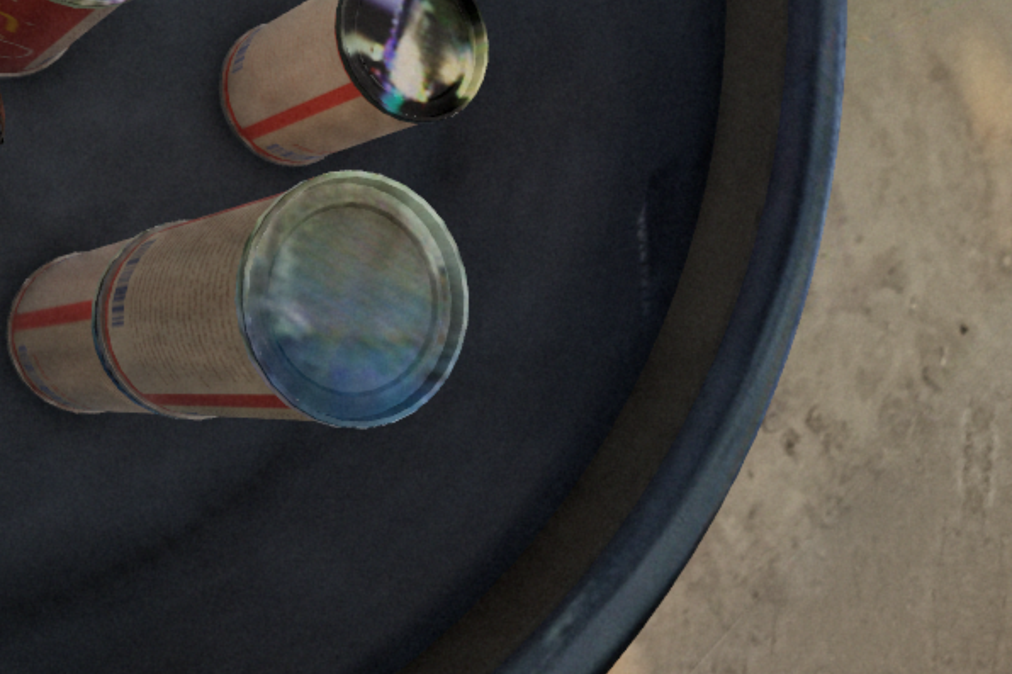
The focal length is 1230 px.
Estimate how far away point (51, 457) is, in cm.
37.8
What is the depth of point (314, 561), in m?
0.360
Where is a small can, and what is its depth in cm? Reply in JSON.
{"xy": [63, 304], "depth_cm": 32.9}
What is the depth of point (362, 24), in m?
0.354
